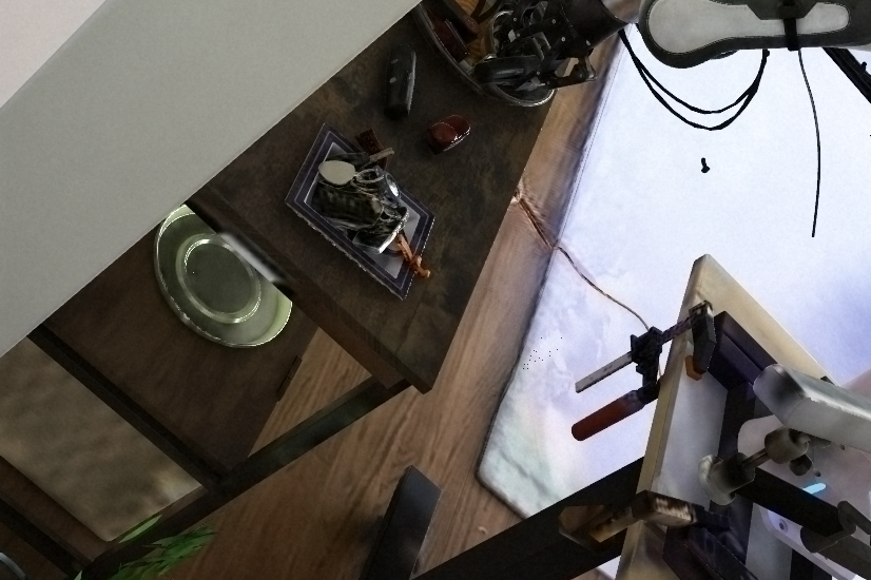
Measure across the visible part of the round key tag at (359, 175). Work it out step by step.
Real size ≈ 8.9 cm
Edges: (319, 163), (398, 188)
Apparent size = √((398 - 319)² + (188 - 163)²) = 83 px
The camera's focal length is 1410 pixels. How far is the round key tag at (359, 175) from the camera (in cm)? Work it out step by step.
Distance = focal length · real size / apparent size = 1410 · 8.9 / 83 = 151.2 cm
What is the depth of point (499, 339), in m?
2.838
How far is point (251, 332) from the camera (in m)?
1.781
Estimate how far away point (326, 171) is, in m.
1.476
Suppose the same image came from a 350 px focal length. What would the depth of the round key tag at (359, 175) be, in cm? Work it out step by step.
Distance = focal length · real size / apparent size = 350 · 8.9 / 83 = 37.5 cm
